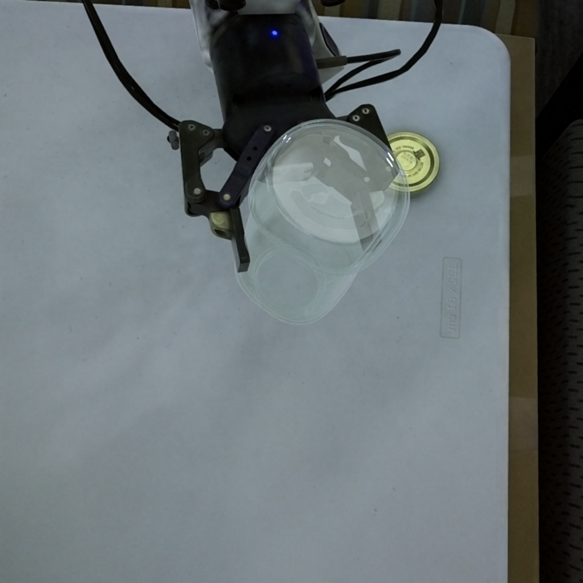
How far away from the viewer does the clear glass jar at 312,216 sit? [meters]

0.28 meters

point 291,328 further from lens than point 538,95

no

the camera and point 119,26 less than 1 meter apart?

yes

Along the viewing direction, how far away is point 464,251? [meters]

0.52 meters

